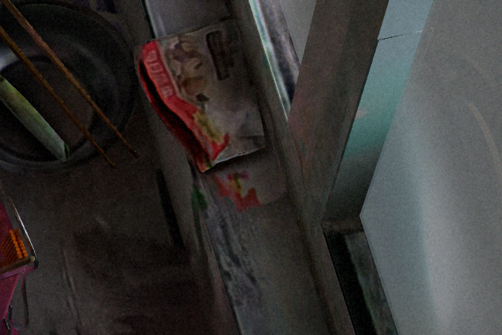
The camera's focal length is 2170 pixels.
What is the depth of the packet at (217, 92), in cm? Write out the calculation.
Physical span ≈ 9.9 cm
Edges: (157, 113), (252, 81)
Span in the image = √((252 - 157)² + (113 - 81)²) = 100 px
Depth = focal length × physical span / span in the image = 2170 × 9.9 / 100 = 214.8 cm
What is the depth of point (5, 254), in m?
1.830
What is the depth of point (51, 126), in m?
2.291
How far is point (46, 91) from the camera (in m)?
2.235
